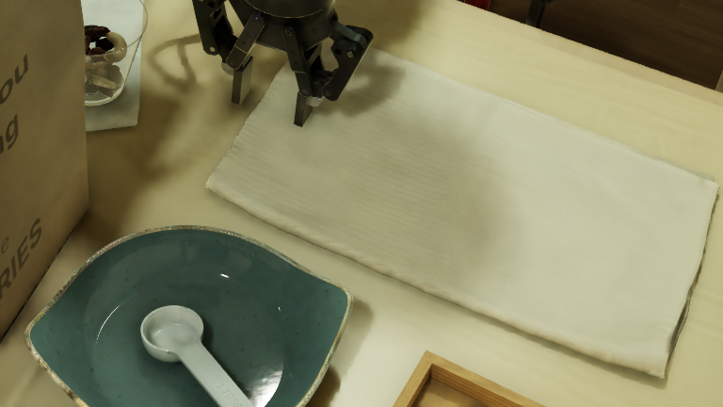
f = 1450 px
Input: Please tell me the depth of the grey measuring spoon at (164, 342) as seen from the camera. Answer in cm. Number only.
Output: 98.2
Input: What's the distance from my viewpoint to the beige folded cloth at (457, 225)? Answer in cm. Number only.
Output: 108.9
Input: depth of point (548, 185)
Answer in cm. Number only.
Output: 113.3
Input: Which lies at the greater depth: the wooden tray at (460, 379) or point (646, 128)?
Output: point (646, 128)
Input: How much is the distance from the beige folded cloth at (457, 225) to the grey measuring spoon at (164, 342)? Answer in cm. Number only.
Output: 24.4
Input: How far does the camera sit from point (177, 345)? Answer in cm. Number only.
Output: 98.1
